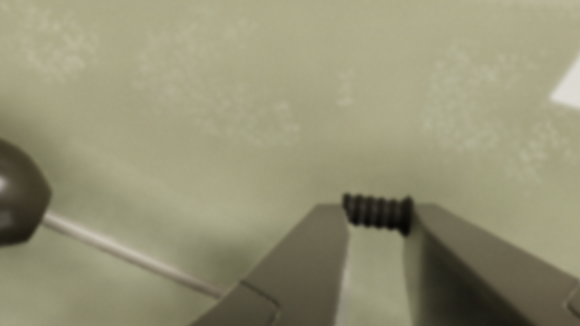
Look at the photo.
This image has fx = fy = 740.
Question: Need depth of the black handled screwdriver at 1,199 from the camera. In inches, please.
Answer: 3.9 in

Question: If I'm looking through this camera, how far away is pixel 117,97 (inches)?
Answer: 4.2 in

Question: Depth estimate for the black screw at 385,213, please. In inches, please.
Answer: 4.1 in

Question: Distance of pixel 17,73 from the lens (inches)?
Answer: 4.1 in

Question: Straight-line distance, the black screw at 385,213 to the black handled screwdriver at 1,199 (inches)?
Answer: 2.1 in

